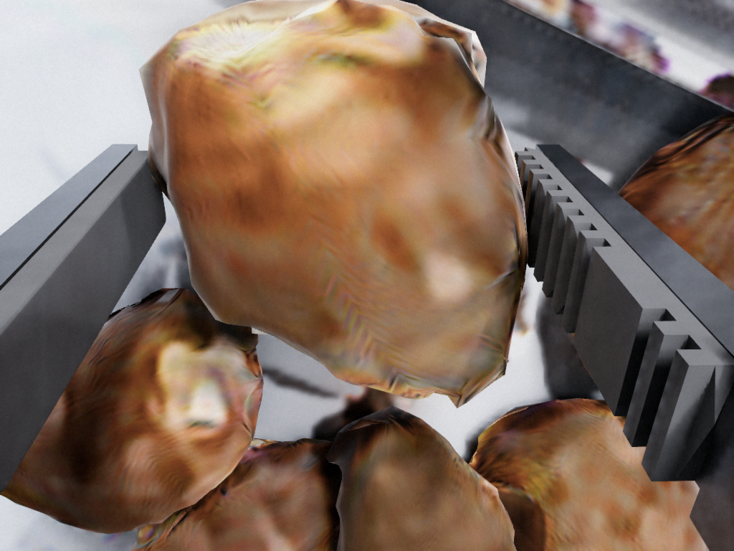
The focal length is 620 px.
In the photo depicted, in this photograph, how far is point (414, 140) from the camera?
68mm

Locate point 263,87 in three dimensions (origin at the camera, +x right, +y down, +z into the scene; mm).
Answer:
(-10, -19, 62)

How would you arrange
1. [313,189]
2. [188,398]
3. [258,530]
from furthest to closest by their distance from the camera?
[258,530] → [188,398] → [313,189]

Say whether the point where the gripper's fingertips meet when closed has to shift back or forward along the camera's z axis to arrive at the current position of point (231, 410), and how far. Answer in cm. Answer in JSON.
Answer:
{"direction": "forward", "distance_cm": 2.0}

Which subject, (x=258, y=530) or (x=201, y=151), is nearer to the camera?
(x=201, y=151)

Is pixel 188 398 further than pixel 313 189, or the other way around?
pixel 188 398

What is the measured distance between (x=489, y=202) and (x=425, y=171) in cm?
1.1

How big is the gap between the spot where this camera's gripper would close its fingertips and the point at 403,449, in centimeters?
4.9

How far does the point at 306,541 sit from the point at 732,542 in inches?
4.10

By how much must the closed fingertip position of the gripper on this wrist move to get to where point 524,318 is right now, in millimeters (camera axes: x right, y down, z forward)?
(40, 24, 48)

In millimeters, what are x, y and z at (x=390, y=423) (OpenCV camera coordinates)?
(4, 27, 114)

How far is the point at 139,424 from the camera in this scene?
0.355 feet

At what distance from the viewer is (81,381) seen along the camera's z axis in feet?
0.37

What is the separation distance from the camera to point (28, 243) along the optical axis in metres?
0.06

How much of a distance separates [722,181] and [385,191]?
0.210 feet

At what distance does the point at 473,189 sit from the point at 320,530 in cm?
9.6

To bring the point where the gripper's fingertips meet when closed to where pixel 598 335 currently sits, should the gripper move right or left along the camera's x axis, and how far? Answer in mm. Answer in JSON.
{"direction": "right", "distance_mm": 27}

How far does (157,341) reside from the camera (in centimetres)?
11.3

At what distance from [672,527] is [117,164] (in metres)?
0.12

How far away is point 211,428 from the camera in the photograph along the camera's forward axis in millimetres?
112

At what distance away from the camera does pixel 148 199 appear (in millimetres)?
87

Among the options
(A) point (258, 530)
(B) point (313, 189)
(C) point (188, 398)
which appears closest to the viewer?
(B) point (313, 189)

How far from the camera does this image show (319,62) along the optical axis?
6.4 centimetres

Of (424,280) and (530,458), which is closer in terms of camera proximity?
(424,280)

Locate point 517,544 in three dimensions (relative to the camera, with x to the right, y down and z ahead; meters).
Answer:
(0.035, 0.062, 0.143)

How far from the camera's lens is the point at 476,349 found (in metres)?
0.09
